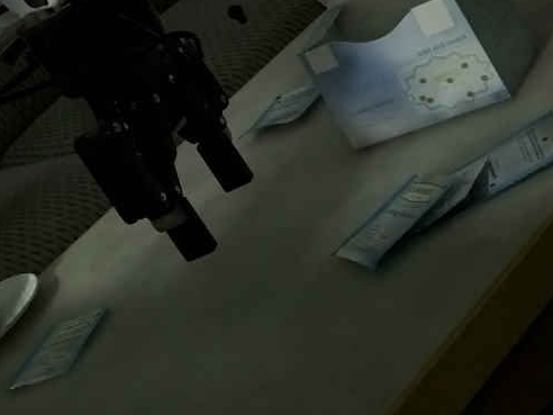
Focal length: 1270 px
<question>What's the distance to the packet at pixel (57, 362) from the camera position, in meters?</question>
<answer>About 0.889 m.</answer>
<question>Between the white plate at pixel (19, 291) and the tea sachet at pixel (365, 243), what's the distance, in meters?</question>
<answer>About 0.407 m.</answer>
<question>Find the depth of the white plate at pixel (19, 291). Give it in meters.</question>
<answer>About 1.058 m.</answer>
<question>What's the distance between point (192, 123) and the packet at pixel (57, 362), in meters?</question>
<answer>About 0.208 m.</answer>
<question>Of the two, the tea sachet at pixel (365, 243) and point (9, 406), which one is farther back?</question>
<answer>Point (9, 406).</answer>
